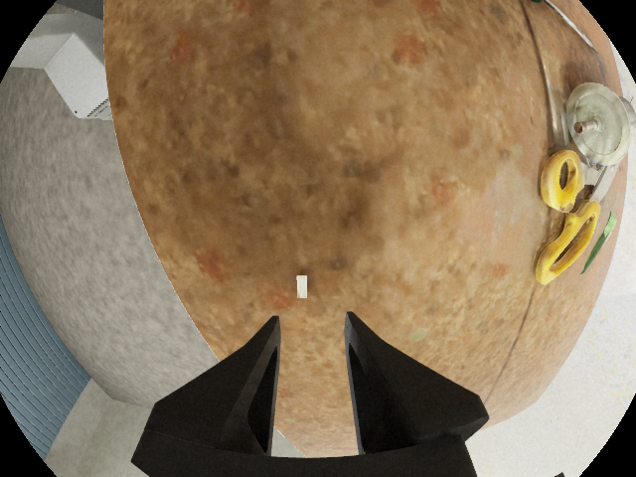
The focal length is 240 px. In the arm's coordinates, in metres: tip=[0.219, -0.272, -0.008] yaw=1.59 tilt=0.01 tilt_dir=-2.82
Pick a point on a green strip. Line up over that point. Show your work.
Green strip: pixel (590, 259)
Where the gripper would land: (311, 287)
Offset right in the image ≈ 0.292 m
Offset up in the image ≈ 0.010 m
Image right, in the arm's axes = (cos(yaw), sin(yaw)) = (cos(1.59), sin(1.59)) = (-0.019, 1.000)
Image up, in the arm's axes = (-sin(yaw), cos(yaw)) = (-1.000, -0.019)
Move = offset right × image right + offset up × image up = 0.292 × (-0.019, 1.000) + 0.010 × (-1.000, -0.019) = (-0.016, 0.292) m
Target = tip + move = (0.219, -0.272) + (-0.016, 0.292) = (0.203, 0.020) m
Length of the move = √((-0.016)² + 0.292²) = 0.292 m
Already lined up (within 0.02 m)? 0.292 ≥ 0.02, so no
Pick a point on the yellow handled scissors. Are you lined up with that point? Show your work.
Yellow handled scissors: pixel (559, 196)
Where the gripper would land: (311, 287)
Offset right in the image ≈ 0.171 m
Offset up in the image ≈ 0.069 m
Image right, in the arm's axes = (cos(yaw), sin(yaw)) = (cos(1.59), sin(1.59)) = (-0.019, 1.000)
Image up, in the arm's axes = (-sin(yaw), cos(yaw)) = (-1.000, -0.019)
Move = offset right × image right + offset up × image up = 0.171 × (-0.019, 1.000) + 0.069 × (-1.000, -0.019) = (-0.072, 0.170) m
Target = tip + move = (0.219, -0.272) + (-0.072, 0.170) = (0.147, -0.102) m
Length of the move = √((-0.072)² + 0.170²) = 0.185 m
Lined up (within 0.02 m)? 0.185 ≥ 0.02, so no
